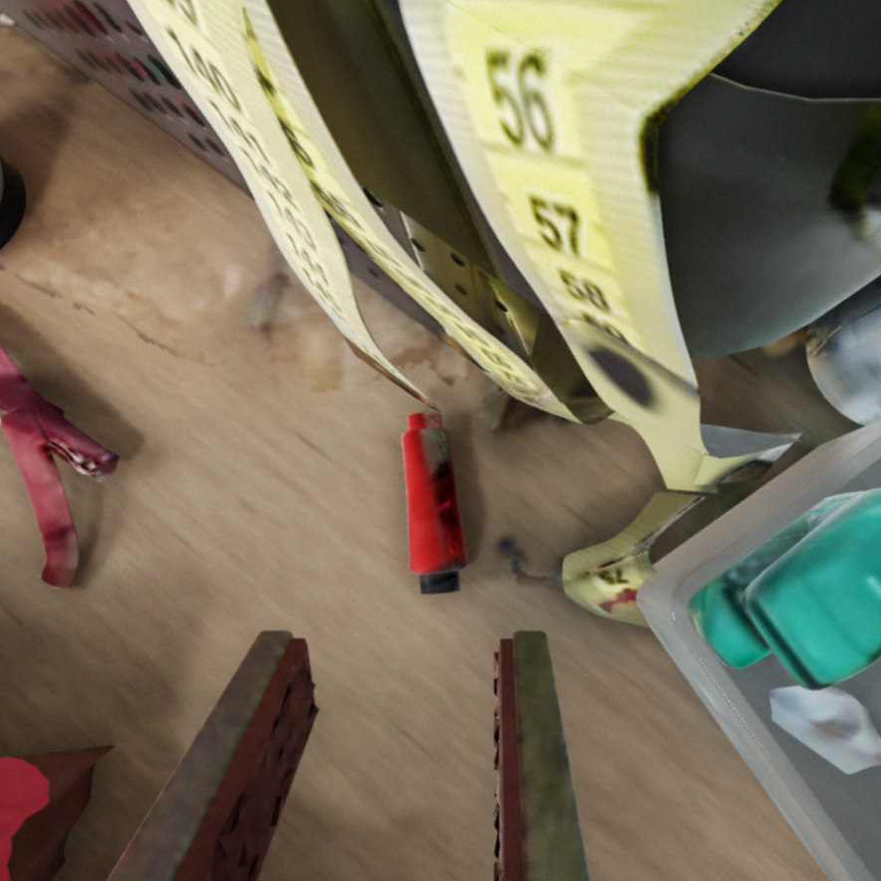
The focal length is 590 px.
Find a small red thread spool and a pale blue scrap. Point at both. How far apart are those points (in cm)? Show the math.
Small red thread spool: at (429, 486), depth ≈ 16.4 cm
Pale blue scrap: at (827, 720), depth ≈ 16.7 cm
Difference in the image plane ≈ 13.1 cm
Depth difference = 16.7 − 16.4 = 0.3 cm
Distance = √(difference in the image plane² + depth difference²) = √(13.1² + 0.3²) = 13.1 cm
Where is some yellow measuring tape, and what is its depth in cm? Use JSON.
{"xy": [566, 30], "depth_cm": 4.0}
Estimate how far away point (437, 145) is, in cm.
6.4
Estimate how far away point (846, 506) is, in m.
0.147
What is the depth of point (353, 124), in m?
0.072
